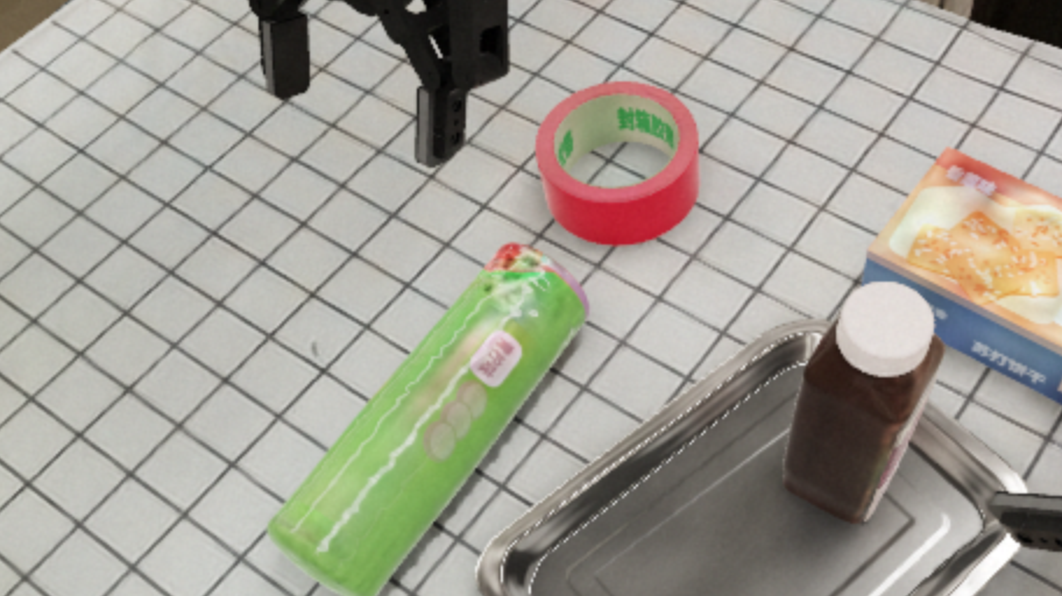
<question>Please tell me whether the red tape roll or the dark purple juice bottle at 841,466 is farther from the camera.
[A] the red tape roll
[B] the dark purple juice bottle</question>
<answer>A</answer>
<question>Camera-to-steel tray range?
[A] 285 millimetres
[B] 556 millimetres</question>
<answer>B</answer>
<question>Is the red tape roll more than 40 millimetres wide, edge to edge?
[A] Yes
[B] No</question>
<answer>A</answer>
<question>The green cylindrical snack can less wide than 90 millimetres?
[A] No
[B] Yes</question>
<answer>B</answer>
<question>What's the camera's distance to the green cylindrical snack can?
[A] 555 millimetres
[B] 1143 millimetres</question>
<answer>A</answer>
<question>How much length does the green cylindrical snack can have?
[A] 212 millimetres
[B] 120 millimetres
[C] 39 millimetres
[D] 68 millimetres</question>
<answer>A</answer>
